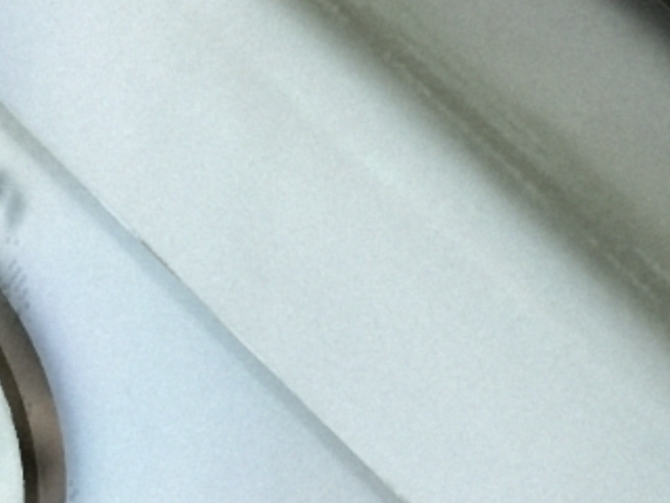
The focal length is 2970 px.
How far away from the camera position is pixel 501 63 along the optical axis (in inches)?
12.37

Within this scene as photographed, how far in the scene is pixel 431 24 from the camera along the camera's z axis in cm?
31.5

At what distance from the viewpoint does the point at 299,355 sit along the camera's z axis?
305 mm

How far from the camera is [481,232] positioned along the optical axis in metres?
0.284

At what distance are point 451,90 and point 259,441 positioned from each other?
1.71 inches

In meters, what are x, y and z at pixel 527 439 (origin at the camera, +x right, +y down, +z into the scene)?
(0.018, 0.018, 0.287)

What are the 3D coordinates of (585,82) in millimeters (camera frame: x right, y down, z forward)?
(26, -18, 315)

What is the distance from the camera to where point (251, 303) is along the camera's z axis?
30.8 cm

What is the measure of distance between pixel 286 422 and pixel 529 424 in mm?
33

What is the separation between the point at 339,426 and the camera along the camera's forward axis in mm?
304

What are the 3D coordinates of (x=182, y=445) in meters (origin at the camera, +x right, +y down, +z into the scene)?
(-0.017, 0.021, 0.322)

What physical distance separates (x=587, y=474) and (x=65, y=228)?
7.2cm

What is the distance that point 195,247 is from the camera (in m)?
0.312

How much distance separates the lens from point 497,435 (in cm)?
28.9

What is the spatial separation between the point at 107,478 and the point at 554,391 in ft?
0.227

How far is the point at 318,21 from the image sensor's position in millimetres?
297
